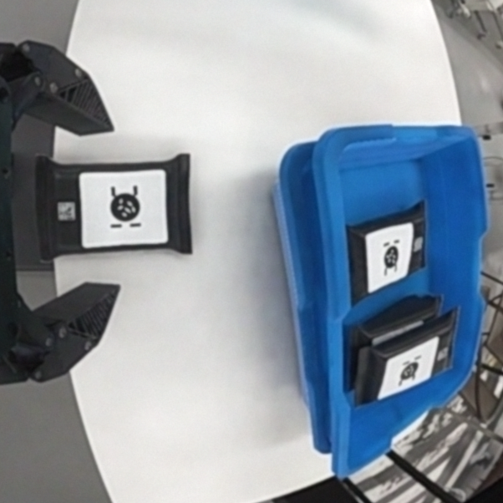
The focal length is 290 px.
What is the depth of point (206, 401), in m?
0.27
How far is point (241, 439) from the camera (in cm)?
27.9
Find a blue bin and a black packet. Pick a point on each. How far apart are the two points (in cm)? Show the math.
Blue bin: pixel (287, 194), depth ~ 19.7 cm
Black packet: pixel (109, 212), depth ~ 20.2 cm
Offset across the image ~ 12.8 cm
Depth offset = 20.2 - 19.7 = 0.5 cm
Total distance = sqrt(offset across the image**2 + depth offset**2) = sqrt(12.8**2 + 0.5**2) = 12.8 cm
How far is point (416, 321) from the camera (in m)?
0.24
